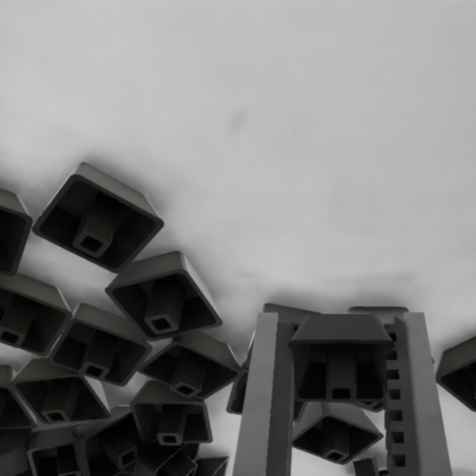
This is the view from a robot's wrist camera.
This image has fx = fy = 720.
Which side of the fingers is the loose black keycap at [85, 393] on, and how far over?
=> left 6.3 centimetres
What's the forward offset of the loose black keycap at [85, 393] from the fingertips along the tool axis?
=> 1.9 centimetres
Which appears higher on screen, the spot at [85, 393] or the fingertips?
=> the fingertips
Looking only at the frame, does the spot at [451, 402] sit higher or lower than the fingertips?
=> lower
